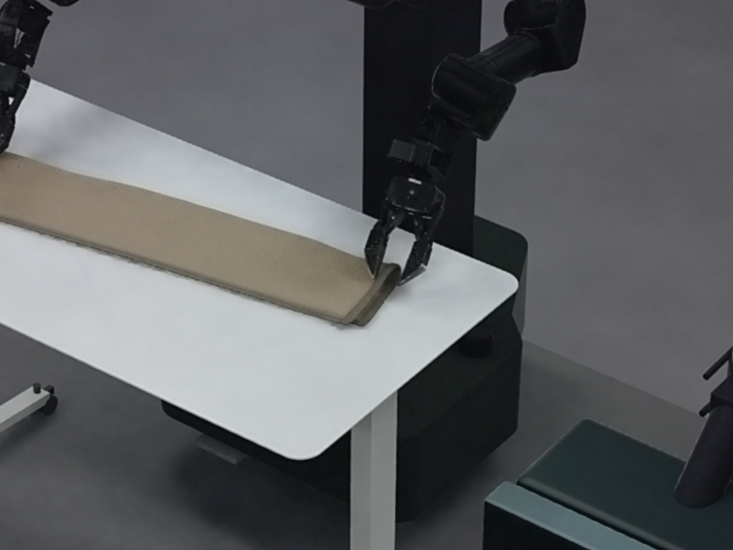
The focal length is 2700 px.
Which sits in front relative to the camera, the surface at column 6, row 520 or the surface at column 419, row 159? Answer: The surface at column 419, row 159.
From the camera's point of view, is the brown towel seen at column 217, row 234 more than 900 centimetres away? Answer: Nope.
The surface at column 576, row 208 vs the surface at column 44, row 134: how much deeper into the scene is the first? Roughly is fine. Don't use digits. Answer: One hundred nineteen centimetres.
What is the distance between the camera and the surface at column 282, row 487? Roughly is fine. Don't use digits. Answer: Five hundred nineteen centimetres.
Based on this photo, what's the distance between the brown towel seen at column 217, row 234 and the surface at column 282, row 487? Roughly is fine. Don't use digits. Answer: Eighty-five centimetres.
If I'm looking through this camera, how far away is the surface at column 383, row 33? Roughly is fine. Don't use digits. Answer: Four hundred eighty-seven centimetres.
